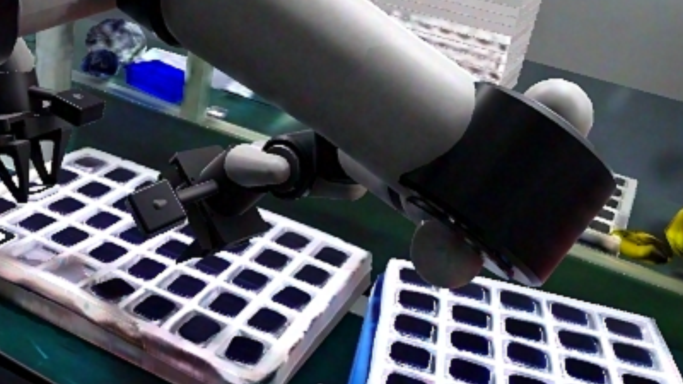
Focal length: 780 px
The distance from the white watch tray @ (45, 272) to the spot at (181, 272) is 6.3 in.
Along the camera's viewing axis, the white watch tray @ (45, 272) is 34.1 in out.
The spot at (309, 31) has a depth from the camera of 14.6 in.
The camera is separated from the spot at (402, 284) by 38.3 in.
The spot at (607, 360) lies at roughly 35.4 in from the camera.
